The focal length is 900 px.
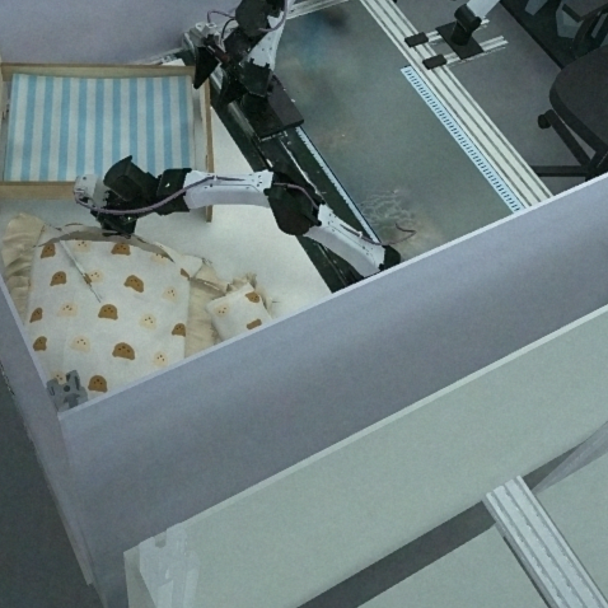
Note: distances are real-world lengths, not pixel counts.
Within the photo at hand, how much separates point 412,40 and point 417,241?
659 mm

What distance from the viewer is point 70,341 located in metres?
1.76

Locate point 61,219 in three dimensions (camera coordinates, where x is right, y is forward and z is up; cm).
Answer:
(-54.9, 202.9, 19.1)

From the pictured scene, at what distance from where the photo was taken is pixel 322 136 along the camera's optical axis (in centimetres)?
224.4

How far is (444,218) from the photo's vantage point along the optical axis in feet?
7.13

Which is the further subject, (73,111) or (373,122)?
(373,122)

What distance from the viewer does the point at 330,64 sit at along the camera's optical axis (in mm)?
2370

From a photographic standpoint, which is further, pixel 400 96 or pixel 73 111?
pixel 400 96

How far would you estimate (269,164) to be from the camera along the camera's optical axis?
2184 millimetres

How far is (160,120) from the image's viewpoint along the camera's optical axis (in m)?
2.09

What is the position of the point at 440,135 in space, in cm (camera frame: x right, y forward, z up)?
(35.1, 230.1, 43.2)

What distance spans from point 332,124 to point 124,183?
70.0 centimetres

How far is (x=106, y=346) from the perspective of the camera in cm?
176.5

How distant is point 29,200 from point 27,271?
0.794ft

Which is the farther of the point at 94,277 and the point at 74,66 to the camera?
the point at 74,66

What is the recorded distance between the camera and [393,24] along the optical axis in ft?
8.14

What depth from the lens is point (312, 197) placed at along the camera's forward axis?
1.77 meters

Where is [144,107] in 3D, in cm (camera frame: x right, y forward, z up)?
(-37.9, 210.8, 46.5)

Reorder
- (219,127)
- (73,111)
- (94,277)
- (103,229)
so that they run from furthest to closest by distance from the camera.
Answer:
1. (219,127)
2. (73,111)
3. (103,229)
4. (94,277)

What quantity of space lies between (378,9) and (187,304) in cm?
112.6

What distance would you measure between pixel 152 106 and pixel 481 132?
851mm

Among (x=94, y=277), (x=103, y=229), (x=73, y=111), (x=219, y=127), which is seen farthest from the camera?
(x=219, y=127)

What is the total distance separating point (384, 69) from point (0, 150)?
1.01 m
